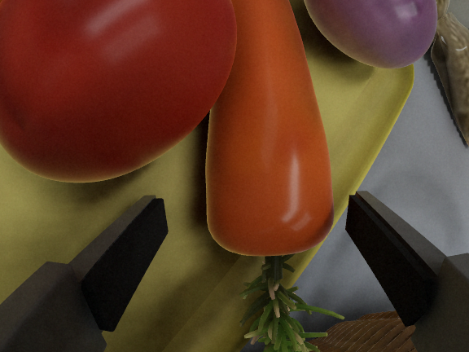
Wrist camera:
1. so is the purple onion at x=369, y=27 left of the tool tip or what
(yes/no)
no
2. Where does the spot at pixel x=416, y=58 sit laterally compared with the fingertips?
My estimate is 8.0 cm right.
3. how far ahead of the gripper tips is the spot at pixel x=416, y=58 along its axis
That'd be 4.5 cm.
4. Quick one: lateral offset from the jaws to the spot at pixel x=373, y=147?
Looks like 6.0 cm right.
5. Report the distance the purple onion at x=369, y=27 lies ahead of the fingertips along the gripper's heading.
I'd say 3.2 cm.
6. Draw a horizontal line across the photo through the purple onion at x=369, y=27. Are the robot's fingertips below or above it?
In the photo, the robot's fingertips are below the purple onion at x=369, y=27.
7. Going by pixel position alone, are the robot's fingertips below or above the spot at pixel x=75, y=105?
In the image, the robot's fingertips are below the spot at pixel x=75, y=105.
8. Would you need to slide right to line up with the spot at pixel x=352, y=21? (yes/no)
yes
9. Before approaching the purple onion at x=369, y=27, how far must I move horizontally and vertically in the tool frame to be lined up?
Go 4.8 cm right and 6.9 cm up.
